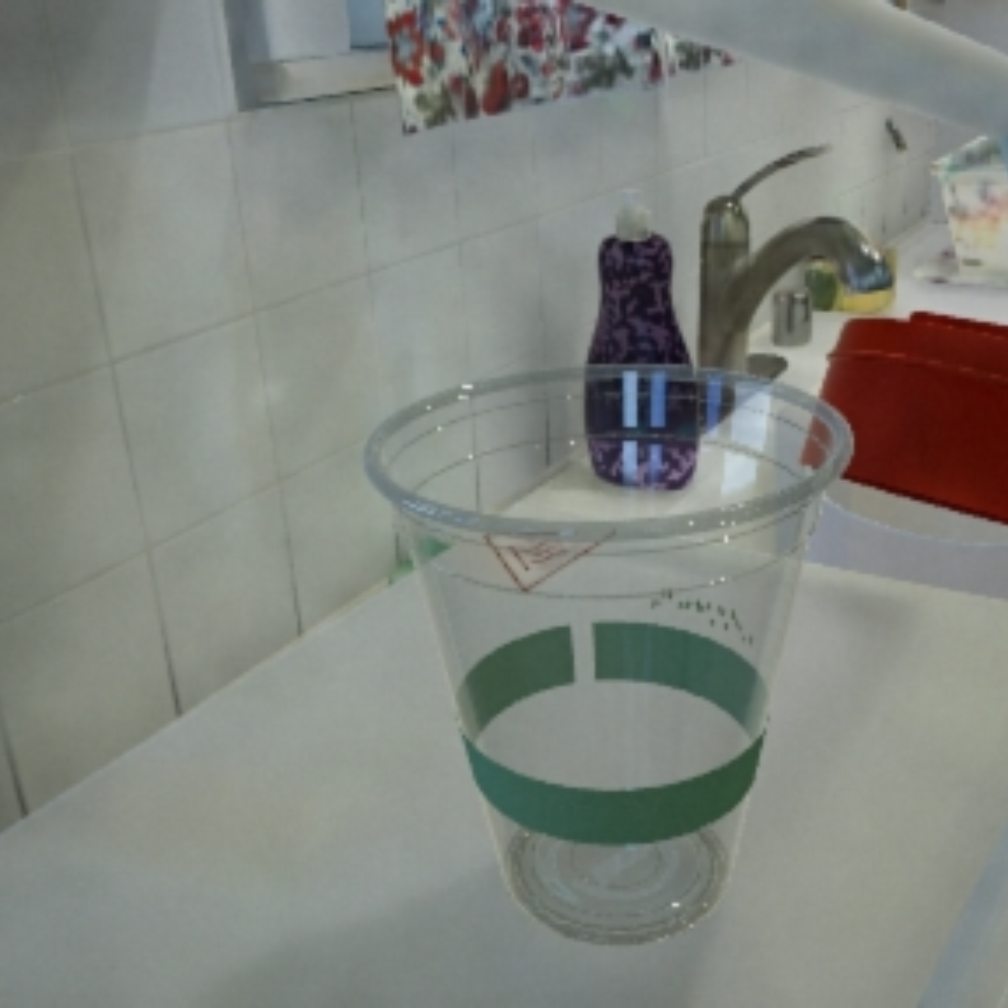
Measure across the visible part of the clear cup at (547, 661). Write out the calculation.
Physical size: about 11.2 cm
Opposite edges: (494, 849), (633, 364)
Size in pixels = sqrt((633 - 494)^2 + (849 - 364)^2) = 505 px
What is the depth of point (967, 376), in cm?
41.1
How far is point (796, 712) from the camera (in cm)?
33.2
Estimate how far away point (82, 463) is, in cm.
62.8
